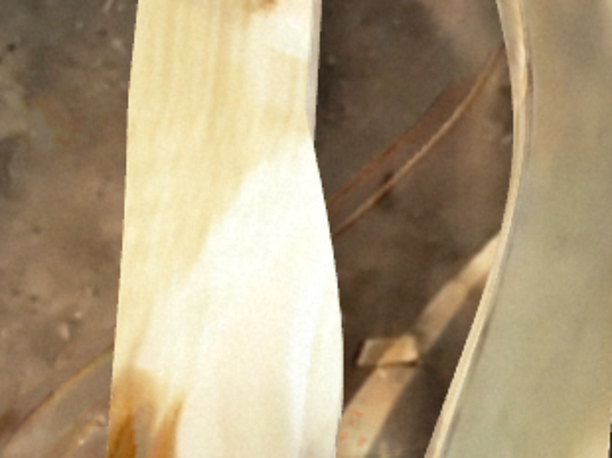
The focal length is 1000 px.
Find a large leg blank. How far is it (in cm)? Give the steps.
Pixel: (216, 362)
Edges: (116, 322), (341, 337)
Apparent size = sqrt((341 - 116)^2 + (337 - 322)^2) = 225 px
Real size: about 6.0 cm
Depth = focal length * real size / apparent size = 1000 * 6.0 / 225 = 26.7 cm
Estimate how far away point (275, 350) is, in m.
0.267
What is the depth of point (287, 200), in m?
0.277
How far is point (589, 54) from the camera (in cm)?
30.7
